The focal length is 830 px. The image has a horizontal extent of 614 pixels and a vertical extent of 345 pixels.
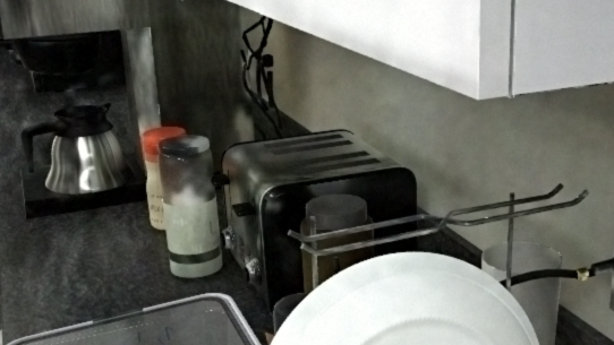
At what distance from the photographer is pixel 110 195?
5.373ft

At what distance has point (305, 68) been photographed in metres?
1.686

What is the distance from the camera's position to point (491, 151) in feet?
3.406

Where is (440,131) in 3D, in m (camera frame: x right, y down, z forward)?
(0.188, -0.058, 1.163)

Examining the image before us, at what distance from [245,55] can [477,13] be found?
1.255 metres

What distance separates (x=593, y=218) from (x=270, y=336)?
0.364 meters

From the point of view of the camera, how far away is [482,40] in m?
0.416

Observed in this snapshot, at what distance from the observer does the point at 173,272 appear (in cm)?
131.9

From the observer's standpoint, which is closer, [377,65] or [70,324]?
[70,324]

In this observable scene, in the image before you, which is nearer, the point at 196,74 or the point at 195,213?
the point at 195,213

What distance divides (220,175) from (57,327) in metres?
0.319

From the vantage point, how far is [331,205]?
3.486 feet

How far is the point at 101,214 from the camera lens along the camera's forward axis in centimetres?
160.6

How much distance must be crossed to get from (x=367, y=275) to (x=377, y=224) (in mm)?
47

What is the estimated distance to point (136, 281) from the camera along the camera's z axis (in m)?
1.312

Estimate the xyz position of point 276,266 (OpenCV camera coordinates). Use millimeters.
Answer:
(-40, 129, 1140)

